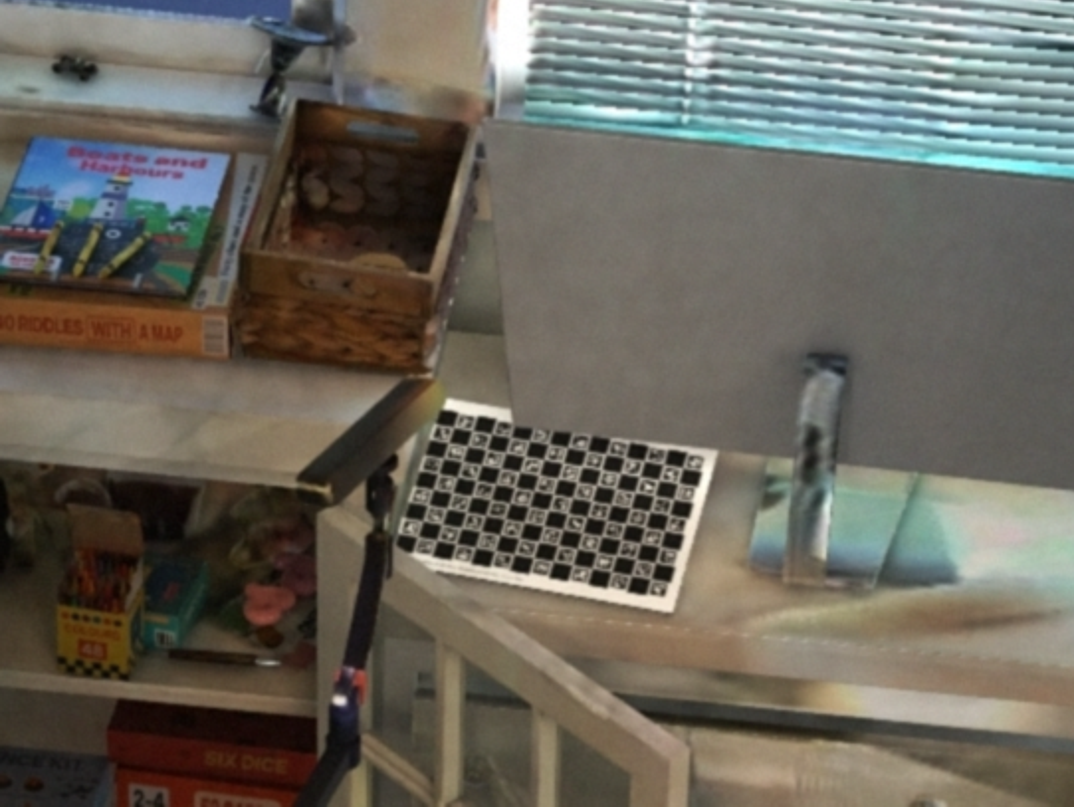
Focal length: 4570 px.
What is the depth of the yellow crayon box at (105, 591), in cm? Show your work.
True size ≈ 8.5 cm
Edges: (57, 590), (142, 593)
Size in the image = √((142 - 57)² + (593 - 590)²) = 85 px
Distance from the camera = focal length × true size / size in the image = 4570 × 8.5 / 85 = 457.0 cm
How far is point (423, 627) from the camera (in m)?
4.36
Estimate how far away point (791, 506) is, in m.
4.48
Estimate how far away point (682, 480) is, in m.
4.58
